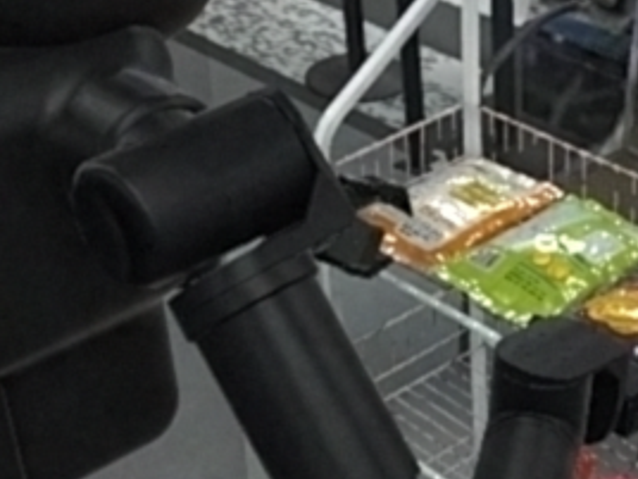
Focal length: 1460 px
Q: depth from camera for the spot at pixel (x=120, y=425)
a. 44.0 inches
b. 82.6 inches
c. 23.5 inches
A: a.
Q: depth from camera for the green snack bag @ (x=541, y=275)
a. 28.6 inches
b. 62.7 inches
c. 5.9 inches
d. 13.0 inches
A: b.
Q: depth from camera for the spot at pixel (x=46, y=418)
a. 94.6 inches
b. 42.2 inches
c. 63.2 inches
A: b.
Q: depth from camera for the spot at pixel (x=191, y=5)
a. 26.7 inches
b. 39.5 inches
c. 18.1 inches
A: b.
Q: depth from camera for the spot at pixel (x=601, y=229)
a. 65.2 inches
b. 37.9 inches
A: a.
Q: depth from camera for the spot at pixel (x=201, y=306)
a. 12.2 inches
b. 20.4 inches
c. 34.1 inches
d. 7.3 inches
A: c.
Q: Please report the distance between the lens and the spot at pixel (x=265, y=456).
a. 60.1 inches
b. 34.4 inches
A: b.
